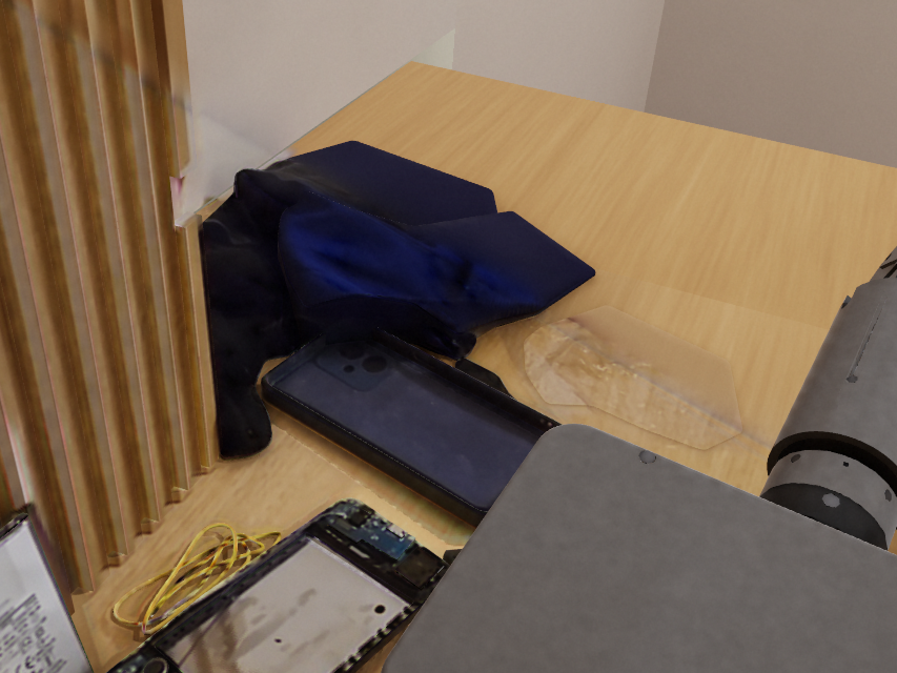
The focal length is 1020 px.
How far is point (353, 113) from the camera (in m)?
0.884
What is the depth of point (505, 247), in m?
0.651
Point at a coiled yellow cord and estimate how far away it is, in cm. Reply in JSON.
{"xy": [170, 611], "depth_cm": 42.5}
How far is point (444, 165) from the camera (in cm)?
81.3
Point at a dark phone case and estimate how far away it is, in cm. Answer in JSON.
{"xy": [396, 426], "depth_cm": 53.5}
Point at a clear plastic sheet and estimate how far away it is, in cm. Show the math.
Location: (663, 381)
Opposite edges: (526, 338), (737, 402)
Size in pixels = sqrt((737 - 526)^2 + (402 - 338)^2) = 220 px
Physical size ≈ 12.9 cm
Depth = focal length * physical size / size in pixels = 1020 * 12.9 / 220 = 59.8 cm
